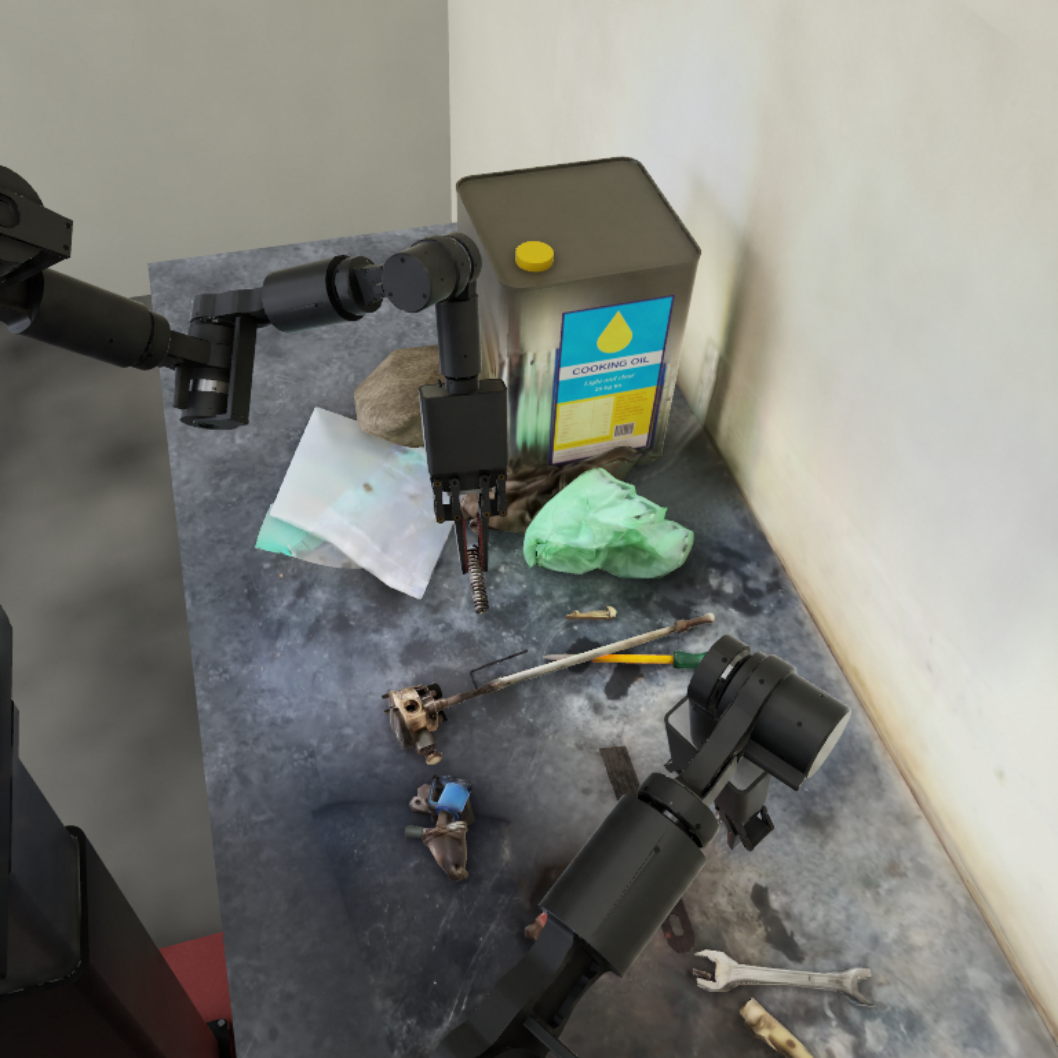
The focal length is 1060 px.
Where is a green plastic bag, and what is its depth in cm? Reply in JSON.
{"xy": [580, 515], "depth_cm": 124.8}
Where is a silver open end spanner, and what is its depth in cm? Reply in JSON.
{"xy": [752, 974], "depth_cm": 102.4}
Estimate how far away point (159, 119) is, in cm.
251.1
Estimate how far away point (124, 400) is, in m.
2.581
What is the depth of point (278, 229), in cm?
281.9
